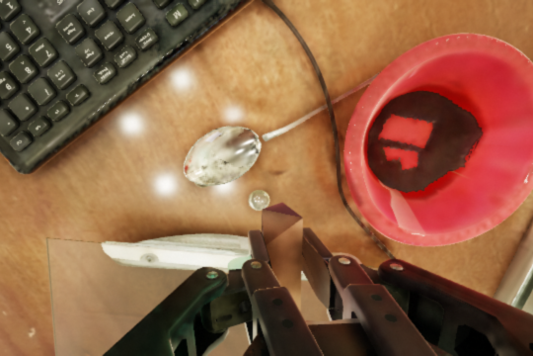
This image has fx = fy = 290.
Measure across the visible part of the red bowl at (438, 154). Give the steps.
True span: about 14.5 cm
Edge pixels: (443, 35), (443, 244)
Span in pixels = 244 - 35 = 209 px
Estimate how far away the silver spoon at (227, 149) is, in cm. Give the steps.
True span: about 6.1 cm
Edge pixels: (195, 182), (248, 129)
Span in pixels = sqrt((248 - 195)^2 + (182 - 129)^2) = 75 px
Distance = focal length * true span / span in pixels = 290 * 6.1 / 75 = 23.6 cm
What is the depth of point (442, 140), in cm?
24.2
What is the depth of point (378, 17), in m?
0.224
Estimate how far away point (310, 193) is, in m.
0.254
